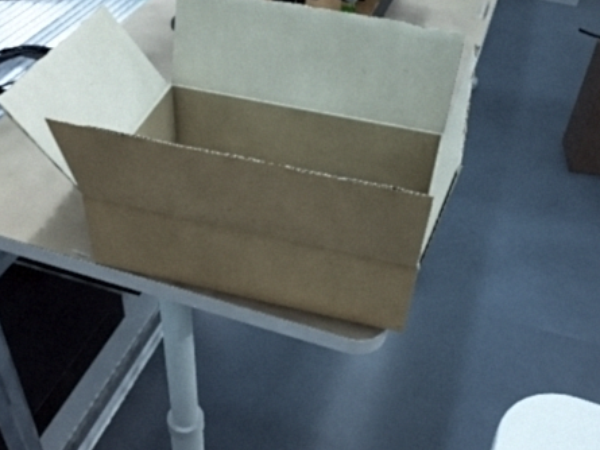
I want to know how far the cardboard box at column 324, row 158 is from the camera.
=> 0.92 m
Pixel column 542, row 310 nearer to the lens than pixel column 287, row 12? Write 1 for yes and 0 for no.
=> 0
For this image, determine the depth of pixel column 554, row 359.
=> 1.90 m
